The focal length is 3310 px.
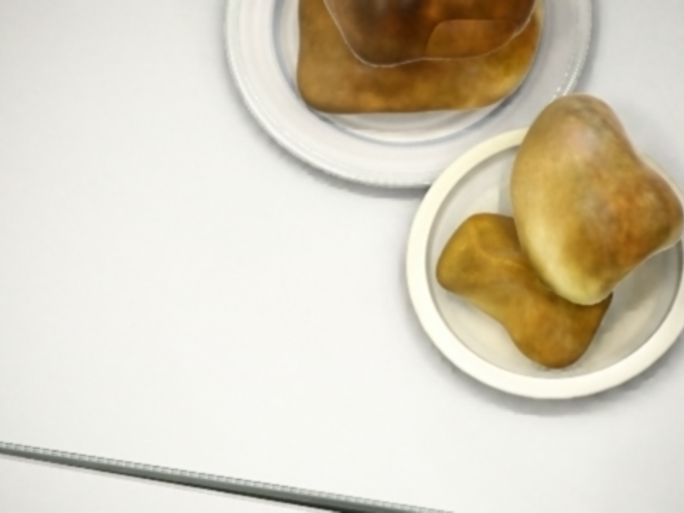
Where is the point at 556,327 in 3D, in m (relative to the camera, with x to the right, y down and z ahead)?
(0.106, 0.035, 1.634)

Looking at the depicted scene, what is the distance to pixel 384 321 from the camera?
1671 mm

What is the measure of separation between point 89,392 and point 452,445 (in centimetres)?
18.6

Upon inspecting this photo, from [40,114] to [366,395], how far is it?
0.234m

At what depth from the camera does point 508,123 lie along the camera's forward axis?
169.9cm

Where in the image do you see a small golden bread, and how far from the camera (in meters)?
(594,201), 1.603 meters

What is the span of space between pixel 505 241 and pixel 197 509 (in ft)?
0.665

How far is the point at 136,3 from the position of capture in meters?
1.750

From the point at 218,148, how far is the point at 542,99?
0.169 m

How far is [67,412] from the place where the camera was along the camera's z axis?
166.6 centimetres

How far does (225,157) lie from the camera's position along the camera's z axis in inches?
67.41

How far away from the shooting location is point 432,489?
1.635m

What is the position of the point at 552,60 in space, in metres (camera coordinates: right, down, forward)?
(0.108, -0.101, 1.708)

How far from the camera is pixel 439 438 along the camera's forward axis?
5.396ft

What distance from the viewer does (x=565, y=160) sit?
1.616 meters
